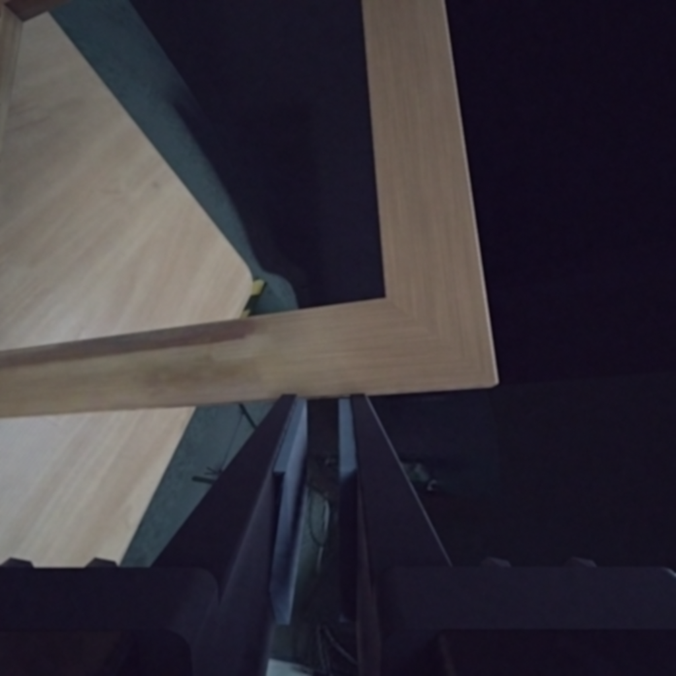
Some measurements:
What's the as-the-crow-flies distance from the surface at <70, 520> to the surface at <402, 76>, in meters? 0.329 m
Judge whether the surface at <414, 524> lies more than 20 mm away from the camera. yep
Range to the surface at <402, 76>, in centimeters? 11.0 cm
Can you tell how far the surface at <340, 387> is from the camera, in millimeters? 97 mm
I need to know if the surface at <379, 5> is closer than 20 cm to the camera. yep
